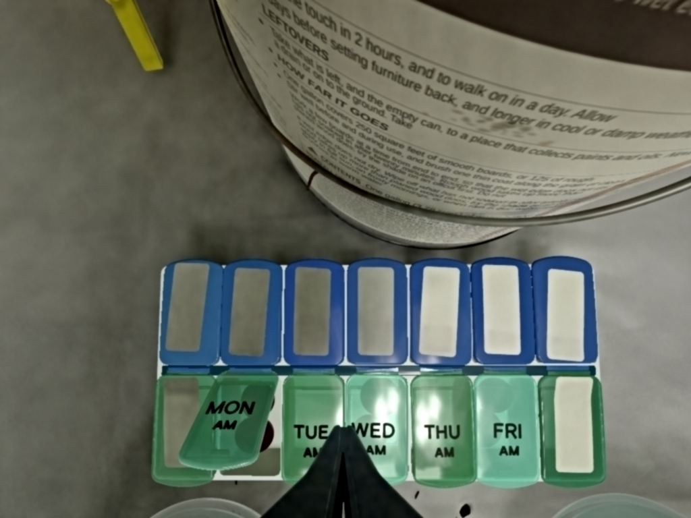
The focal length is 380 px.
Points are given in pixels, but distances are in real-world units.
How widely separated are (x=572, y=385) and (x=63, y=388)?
23.3 centimetres

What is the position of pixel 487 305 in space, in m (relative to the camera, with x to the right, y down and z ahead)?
(0.059, 0.019, 0.157)

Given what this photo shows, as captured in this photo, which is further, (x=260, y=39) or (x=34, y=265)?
(x=34, y=265)

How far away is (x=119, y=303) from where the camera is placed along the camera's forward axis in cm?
19.0

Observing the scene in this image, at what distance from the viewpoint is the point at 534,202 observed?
0.094m

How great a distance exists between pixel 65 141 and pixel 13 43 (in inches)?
2.48

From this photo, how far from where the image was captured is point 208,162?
0.196 m

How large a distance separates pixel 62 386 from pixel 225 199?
0.122m

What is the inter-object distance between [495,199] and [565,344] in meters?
0.096

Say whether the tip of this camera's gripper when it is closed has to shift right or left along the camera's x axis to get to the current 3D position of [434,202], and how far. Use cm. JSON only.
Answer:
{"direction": "right", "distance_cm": 2.5}

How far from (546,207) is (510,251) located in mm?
95

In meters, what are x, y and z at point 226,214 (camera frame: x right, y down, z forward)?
(-0.060, -0.022, 0.192)

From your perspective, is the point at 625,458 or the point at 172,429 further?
the point at 625,458

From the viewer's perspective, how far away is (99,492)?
0.182 meters

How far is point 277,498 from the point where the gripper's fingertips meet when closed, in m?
0.095

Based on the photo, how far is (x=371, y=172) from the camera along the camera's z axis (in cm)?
9.9

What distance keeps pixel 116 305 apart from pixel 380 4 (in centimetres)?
19.6

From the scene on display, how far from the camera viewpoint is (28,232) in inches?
7.60

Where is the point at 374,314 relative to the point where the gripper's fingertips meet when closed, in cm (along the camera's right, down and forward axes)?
(1.3, -3.1, 4.0)

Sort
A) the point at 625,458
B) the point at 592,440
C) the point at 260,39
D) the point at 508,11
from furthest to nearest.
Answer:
1. the point at 625,458
2. the point at 592,440
3. the point at 260,39
4. the point at 508,11

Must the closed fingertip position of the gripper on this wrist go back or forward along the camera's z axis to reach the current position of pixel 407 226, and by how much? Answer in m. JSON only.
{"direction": "forward", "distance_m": 0.028}

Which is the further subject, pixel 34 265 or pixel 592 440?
pixel 34 265

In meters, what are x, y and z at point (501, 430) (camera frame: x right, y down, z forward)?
(0.062, 0.069, 0.152)

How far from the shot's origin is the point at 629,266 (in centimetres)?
18.7

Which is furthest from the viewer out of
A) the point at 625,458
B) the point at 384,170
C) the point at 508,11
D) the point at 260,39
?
the point at 625,458

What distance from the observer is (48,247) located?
19.2cm

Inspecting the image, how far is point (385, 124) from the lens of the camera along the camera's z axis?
0.228ft
